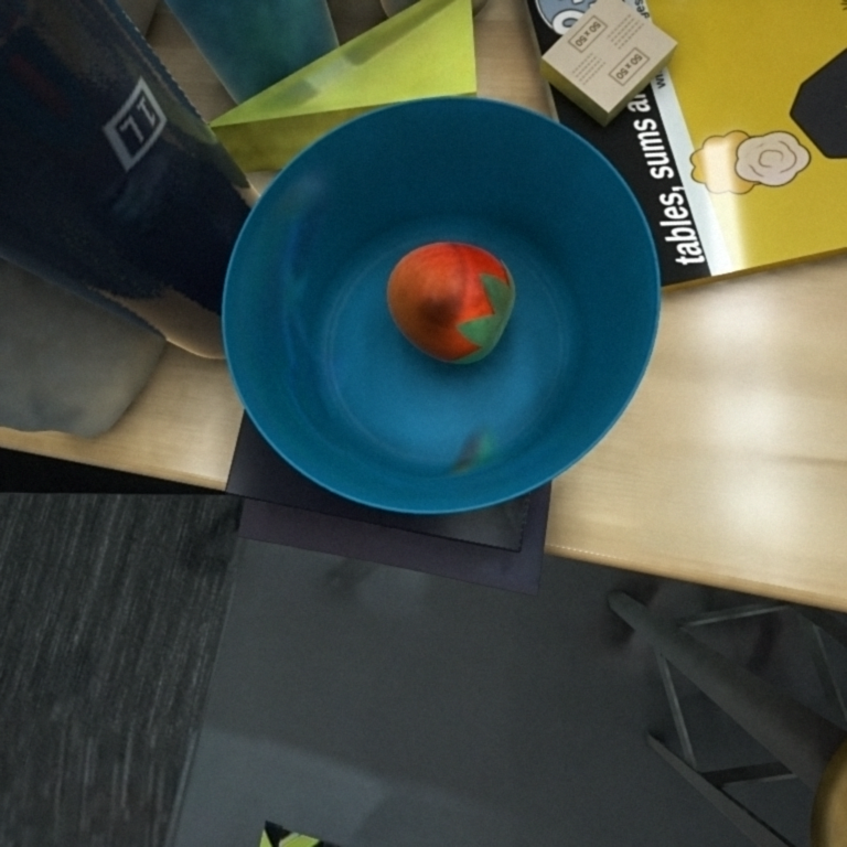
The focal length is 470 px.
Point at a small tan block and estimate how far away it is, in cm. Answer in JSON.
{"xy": [598, 49], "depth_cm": 24.8}
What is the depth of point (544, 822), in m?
1.100
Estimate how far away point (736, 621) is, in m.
1.105
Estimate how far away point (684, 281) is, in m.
0.234
